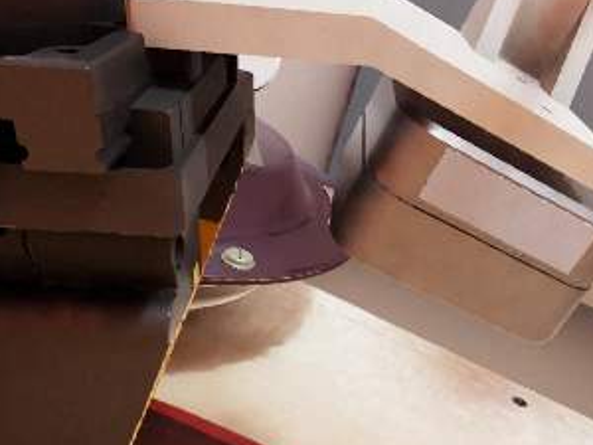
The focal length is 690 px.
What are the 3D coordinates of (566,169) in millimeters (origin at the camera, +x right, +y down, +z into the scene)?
(37, -7, 93)

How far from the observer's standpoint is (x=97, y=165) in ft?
0.268

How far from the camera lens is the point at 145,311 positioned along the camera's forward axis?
0.104 meters

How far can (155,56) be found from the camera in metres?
0.098

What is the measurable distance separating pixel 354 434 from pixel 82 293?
0.157 metres

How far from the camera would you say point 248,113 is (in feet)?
0.467

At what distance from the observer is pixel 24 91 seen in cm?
7.9

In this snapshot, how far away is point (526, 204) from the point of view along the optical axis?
9.5cm

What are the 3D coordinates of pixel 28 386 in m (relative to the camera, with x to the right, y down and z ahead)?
(-0.040, 0.025, 0.109)

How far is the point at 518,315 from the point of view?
0.336 ft

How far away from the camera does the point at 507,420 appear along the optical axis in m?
0.275

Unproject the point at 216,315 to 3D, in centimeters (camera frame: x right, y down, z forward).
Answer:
(-3.2, 3.9, 29.0)

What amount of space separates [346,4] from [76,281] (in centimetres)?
5.6

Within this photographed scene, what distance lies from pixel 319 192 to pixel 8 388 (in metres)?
0.210

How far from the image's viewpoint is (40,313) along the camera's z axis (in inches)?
4.11

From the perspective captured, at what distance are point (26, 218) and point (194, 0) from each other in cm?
3.4
